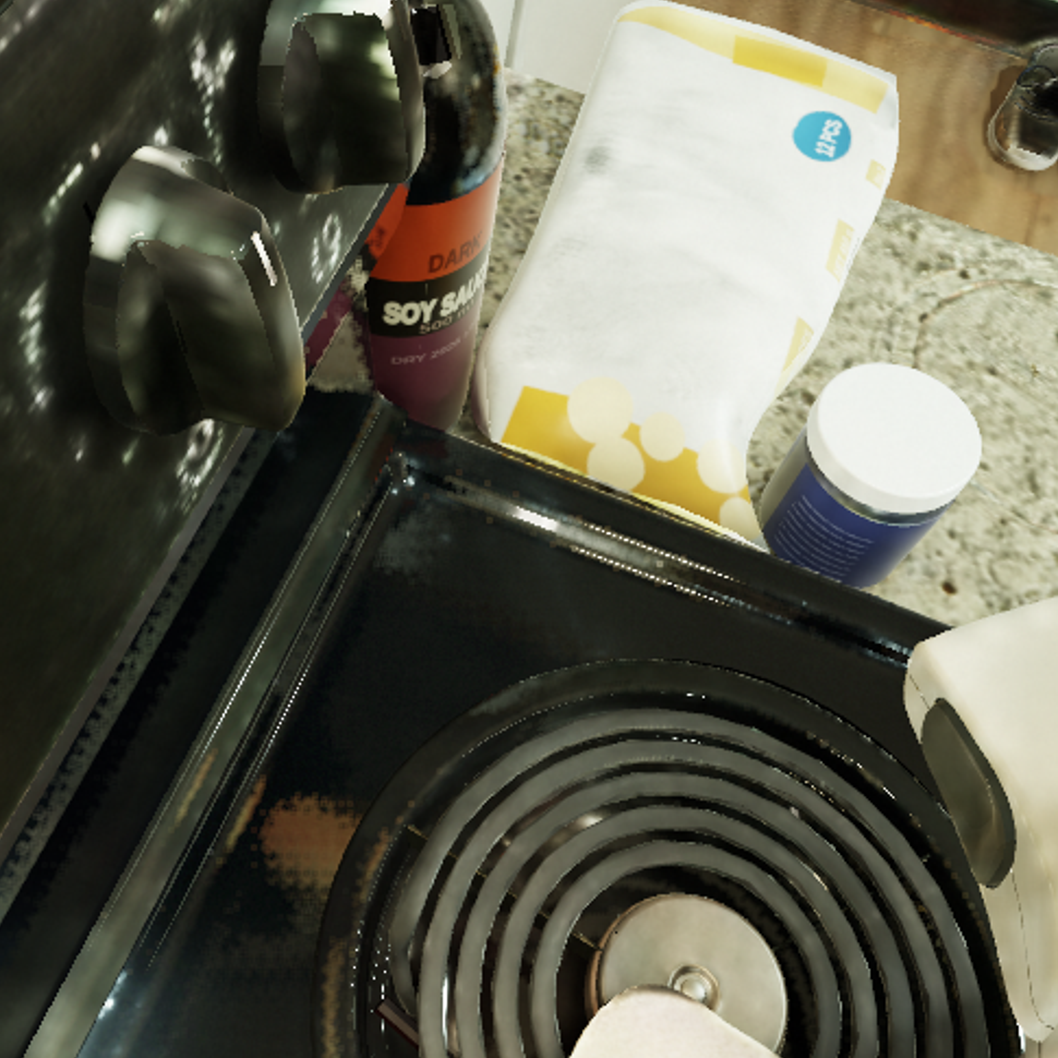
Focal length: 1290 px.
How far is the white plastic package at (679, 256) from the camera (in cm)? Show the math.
True size ≈ 13.7 cm
Edges: (545, 206), (830, 314)
Apparent size = √((830 - 545)² + (314 - 206)²) = 305 px
Depth = focal length · true size / apparent size = 1290 · 13.7 / 305 = 57.9 cm
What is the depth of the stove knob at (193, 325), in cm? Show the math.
True size ≈ 5.5 cm
Edges: (186, 151), (197, 422)
Apparent size = √((197 - 186)² + (422 - 151)²) = 271 px
Depth = focal length · true size / apparent size = 1290 · 5.5 / 271 = 26.2 cm
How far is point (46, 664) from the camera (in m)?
0.266
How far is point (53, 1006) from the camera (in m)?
0.381
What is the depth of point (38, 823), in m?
0.286
